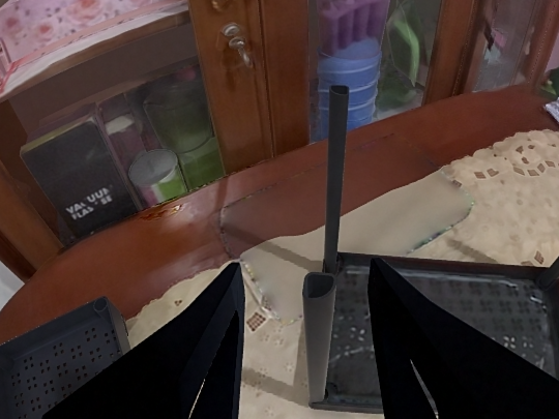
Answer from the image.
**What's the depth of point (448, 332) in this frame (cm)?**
I'd say 6.4 centimeters.

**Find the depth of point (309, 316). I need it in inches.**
6.3 inches.

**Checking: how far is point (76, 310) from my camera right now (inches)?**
The camera is 13.5 inches from point (76, 310).

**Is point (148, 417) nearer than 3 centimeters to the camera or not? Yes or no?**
No

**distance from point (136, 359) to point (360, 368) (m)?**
0.330 meters

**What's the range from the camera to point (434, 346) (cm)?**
Looks like 6.1 centimeters.

